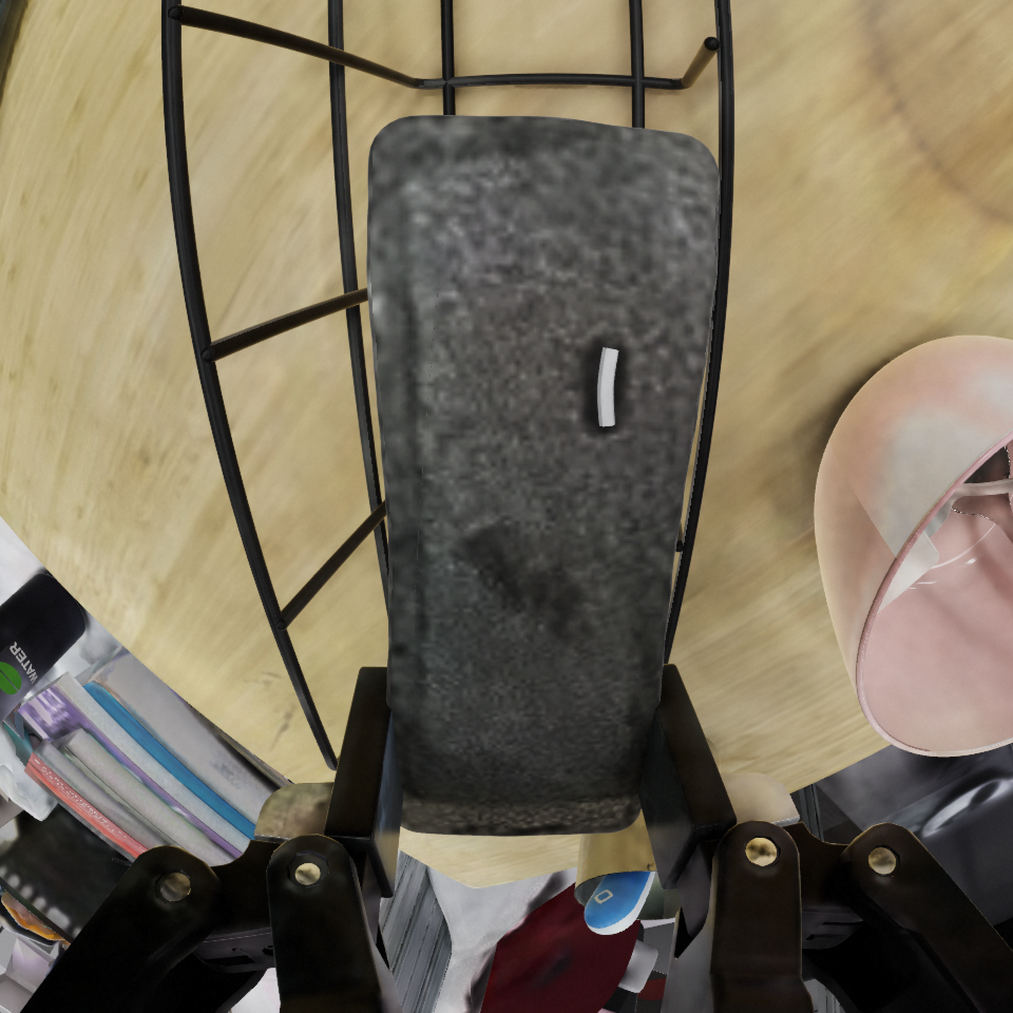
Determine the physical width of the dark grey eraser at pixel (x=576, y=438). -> approximately 4.3 cm
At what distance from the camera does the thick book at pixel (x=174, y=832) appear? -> approximately 44.2 cm
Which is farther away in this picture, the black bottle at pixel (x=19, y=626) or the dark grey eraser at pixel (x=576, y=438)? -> the black bottle
